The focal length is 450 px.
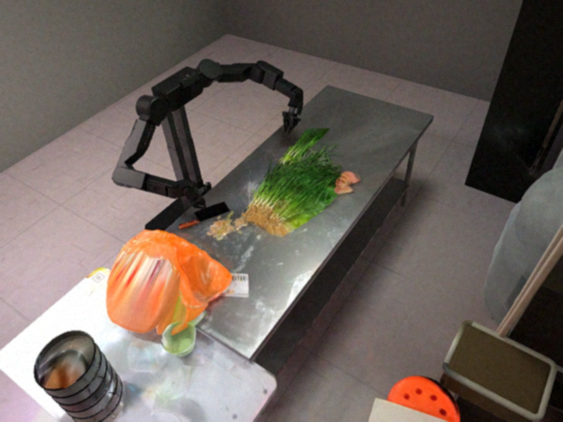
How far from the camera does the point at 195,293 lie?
202.6 cm

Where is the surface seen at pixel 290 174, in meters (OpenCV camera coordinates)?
(0.050, -0.197, 2.438)

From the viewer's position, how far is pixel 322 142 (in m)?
2.781

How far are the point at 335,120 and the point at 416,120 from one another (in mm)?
516

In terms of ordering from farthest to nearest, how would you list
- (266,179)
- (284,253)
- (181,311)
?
(266,179) → (284,253) → (181,311)

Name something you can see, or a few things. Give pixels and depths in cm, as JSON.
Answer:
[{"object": "cleaver", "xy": [215, 208], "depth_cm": 241.7}, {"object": "round metal container", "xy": [59, 367], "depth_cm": 151.1}, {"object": "orange plastic bag", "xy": [136, 283], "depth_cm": 194.7}, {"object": "pale green container", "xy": [183, 348], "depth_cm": 190.4}]

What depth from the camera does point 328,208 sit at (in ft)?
7.809

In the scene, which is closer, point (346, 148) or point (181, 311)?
point (181, 311)

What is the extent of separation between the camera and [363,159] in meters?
2.652

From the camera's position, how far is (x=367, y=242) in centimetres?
294.8

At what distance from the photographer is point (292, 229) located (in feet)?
7.503

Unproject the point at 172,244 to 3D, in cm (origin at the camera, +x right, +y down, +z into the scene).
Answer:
(-51.2, 16.0, 212.7)

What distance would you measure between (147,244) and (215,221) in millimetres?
422

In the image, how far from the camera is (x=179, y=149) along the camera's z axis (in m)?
2.637

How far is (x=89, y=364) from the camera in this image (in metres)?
1.518

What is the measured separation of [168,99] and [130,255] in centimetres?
79.0

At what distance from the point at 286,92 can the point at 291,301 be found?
1237 mm

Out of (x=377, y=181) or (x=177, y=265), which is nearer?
(x=177, y=265)
